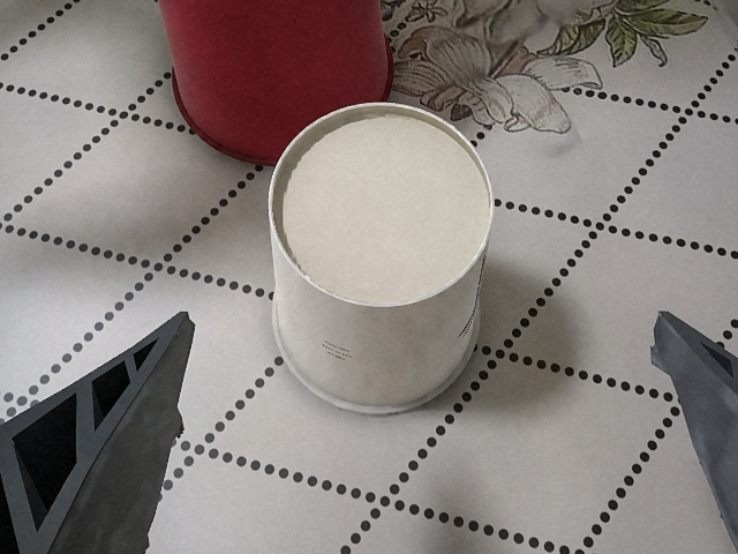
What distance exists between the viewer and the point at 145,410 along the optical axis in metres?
0.095

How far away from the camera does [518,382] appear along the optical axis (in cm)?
23.0

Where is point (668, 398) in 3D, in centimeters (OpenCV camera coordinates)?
(10.3, 4.2, 22.9)

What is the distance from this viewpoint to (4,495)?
83 millimetres

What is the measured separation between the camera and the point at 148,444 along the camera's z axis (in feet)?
0.317

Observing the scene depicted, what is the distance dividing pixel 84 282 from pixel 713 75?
260 millimetres

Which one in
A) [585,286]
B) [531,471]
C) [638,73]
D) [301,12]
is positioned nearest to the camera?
[301,12]

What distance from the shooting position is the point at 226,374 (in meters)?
0.231

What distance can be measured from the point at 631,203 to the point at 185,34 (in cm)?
17.1

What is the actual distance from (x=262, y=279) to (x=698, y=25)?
21.0 centimetres

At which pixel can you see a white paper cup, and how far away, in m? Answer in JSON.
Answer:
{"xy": [356, 237], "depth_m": 0.156}

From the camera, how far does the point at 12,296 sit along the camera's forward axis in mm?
240

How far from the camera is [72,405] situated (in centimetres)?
9.3

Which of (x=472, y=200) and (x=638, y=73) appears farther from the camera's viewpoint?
(x=638, y=73)

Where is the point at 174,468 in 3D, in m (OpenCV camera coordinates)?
(-0.064, 0.063, 0.220)

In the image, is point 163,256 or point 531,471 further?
point 163,256

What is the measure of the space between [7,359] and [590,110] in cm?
23.8

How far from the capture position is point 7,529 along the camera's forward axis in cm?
8.4
